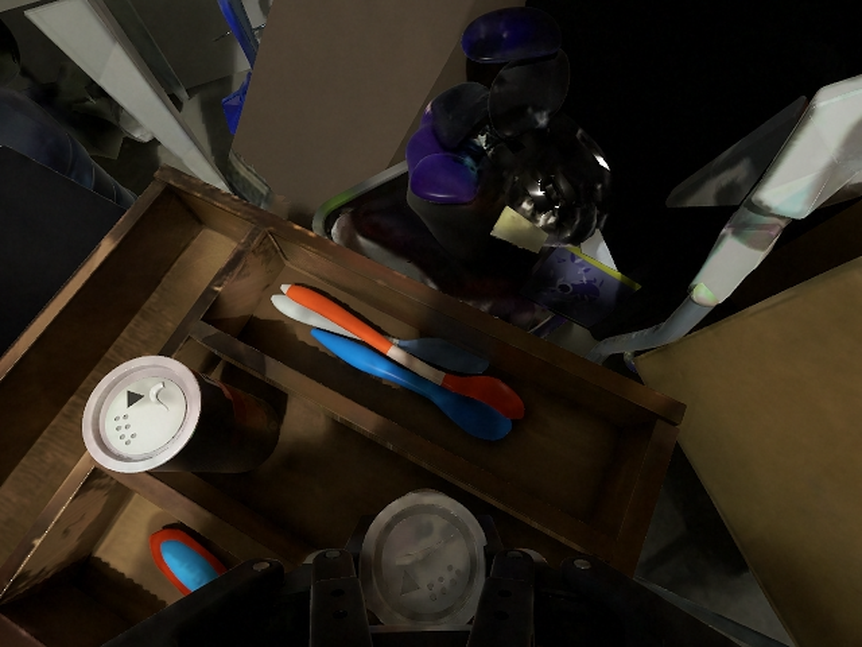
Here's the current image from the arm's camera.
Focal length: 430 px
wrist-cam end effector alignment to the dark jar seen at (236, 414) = 8 cm left, 5 cm up.
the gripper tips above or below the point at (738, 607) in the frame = Above.
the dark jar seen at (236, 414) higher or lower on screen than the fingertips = Higher.
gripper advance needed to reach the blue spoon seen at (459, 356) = 7 cm.
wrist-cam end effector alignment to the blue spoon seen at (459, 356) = 2 cm right, 7 cm up.
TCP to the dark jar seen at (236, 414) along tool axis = 1 cm.
